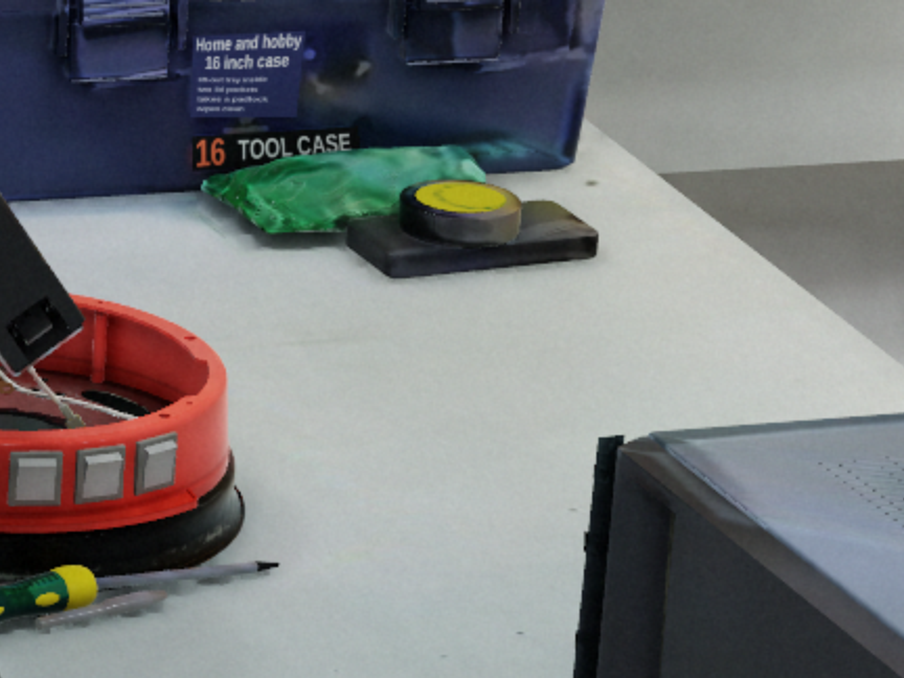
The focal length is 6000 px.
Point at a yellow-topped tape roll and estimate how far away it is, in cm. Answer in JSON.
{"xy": [463, 206], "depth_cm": 324.4}
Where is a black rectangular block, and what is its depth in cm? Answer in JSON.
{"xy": [551, 227], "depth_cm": 327.4}
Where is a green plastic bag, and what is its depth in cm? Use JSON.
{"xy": [314, 191], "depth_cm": 327.6}
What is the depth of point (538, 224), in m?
3.276
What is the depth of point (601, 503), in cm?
258.9
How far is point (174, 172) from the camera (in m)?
3.329
